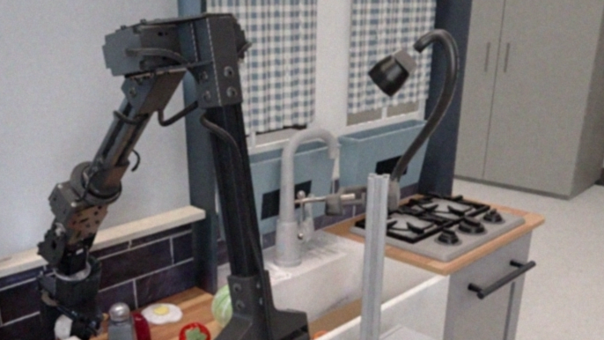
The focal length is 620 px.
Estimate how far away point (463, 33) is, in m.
1.231
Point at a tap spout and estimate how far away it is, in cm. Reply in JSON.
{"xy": [332, 146], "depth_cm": 103.5}
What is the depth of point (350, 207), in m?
1.254
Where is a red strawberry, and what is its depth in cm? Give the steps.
Position in the image: (192, 333)
Edge pixels: (178, 338), (211, 338)
Size in pixels = 211 - 178 = 33 px
True size ~ 4.0 cm
Distance from the camera = focal length * true size / size in pixels = 620 * 4.0 / 33 = 75.2 cm
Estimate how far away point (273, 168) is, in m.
1.001
